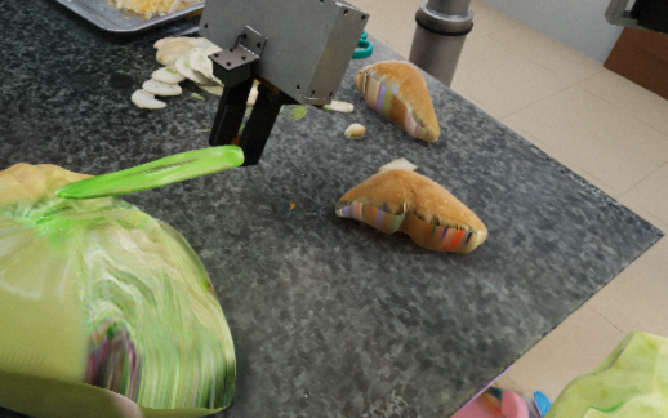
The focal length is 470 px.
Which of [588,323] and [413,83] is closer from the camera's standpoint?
[413,83]

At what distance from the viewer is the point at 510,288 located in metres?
0.473

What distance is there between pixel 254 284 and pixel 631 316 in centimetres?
146.0

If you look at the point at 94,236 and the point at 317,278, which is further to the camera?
the point at 317,278

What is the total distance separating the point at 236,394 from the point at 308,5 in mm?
313

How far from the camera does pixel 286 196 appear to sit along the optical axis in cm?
53.2

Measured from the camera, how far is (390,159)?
0.597 meters

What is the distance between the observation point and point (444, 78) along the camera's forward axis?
1.250 m

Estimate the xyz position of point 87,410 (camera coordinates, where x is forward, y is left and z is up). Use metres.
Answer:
(0.303, 0.161, -0.132)

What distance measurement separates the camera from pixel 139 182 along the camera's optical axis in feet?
1.121

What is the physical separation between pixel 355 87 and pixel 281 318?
1.337ft

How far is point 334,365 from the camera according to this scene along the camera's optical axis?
0.396 m

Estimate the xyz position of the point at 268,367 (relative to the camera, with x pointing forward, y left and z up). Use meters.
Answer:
(0.389, 0.054, -0.132)

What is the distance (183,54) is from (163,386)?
50.9 cm

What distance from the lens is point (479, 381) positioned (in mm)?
400

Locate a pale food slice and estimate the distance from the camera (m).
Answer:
[168, 76], 0.663 m

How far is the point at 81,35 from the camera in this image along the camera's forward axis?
2.404 ft

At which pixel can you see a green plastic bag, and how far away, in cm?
(70, 310), 27.8 cm

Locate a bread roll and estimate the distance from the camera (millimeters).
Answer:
(433, 205), 465 millimeters

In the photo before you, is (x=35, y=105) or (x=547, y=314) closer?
(x=547, y=314)

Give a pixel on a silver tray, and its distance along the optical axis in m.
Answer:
[130,23], 0.771 m
